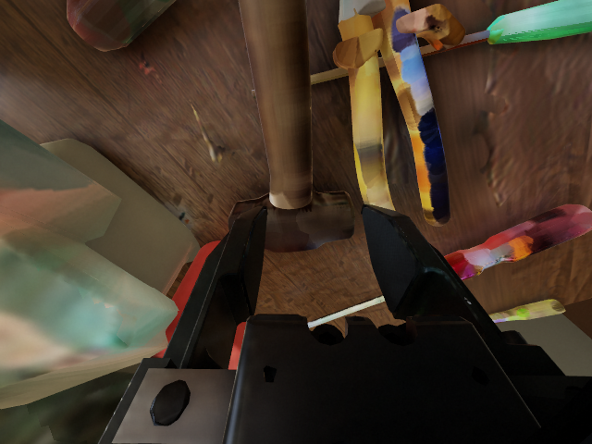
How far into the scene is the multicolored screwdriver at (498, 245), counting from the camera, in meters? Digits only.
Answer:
0.170
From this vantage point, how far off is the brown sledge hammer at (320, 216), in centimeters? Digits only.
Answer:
13.4
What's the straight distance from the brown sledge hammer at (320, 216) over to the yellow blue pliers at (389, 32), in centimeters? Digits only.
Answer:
9.7
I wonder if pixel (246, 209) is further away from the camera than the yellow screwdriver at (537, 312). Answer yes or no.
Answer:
no
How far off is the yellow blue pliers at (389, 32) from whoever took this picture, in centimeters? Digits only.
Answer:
9.6
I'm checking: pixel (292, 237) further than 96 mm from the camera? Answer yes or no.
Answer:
yes
